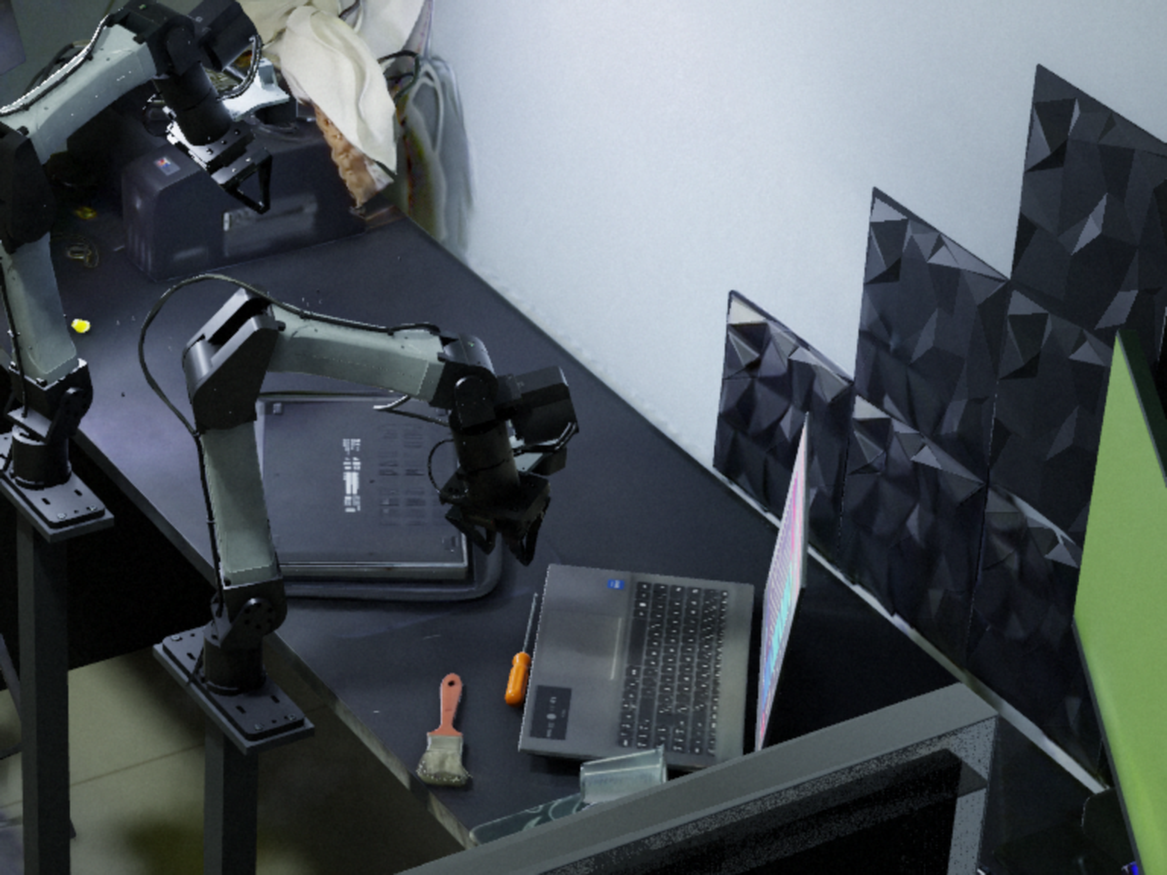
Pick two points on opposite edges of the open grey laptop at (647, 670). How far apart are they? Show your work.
True span: about 22.8 cm
Edge pixels: (533, 659), (747, 681)
Apparent span = sqrt((747 - 533)^2 + (681 - 659)^2) = 215 px
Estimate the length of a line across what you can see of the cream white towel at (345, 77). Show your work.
True span: about 10.9 cm
Edge pixels: (302, 101), (376, 60)
Apparent span = sqrt((376 - 302)^2 + (101 - 60)^2) = 85 px
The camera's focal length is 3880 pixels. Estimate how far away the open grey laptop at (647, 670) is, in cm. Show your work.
Depth = focal length * true span / apparent span = 3880 * 22.8 / 215 = 411.5 cm
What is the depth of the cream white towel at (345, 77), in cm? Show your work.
Depth = focal length * true span / apparent span = 3880 * 10.9 / 85 = 497.6 cm
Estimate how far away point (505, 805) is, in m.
3.941
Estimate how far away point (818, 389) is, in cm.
442.2
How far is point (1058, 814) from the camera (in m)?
3.981
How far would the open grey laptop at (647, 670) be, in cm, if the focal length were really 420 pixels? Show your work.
Depth = focal length * true span / apparent span = 420 * 22.8 / 215 = 44.5 cm
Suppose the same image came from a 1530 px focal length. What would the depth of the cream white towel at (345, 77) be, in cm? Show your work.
Depth = focal length * true span / apparent span = 1530 * 10.9 / 85 = 196.2 cm
